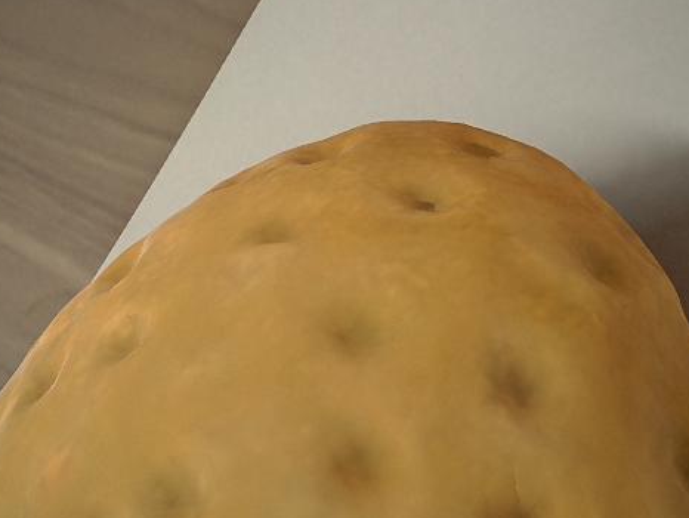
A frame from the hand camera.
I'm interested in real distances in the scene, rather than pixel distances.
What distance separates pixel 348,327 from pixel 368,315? It's about 2 millimetres.
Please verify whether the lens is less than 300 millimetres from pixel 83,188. yes
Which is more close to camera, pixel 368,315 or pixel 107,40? Pretty sure it's pixel 368,315.
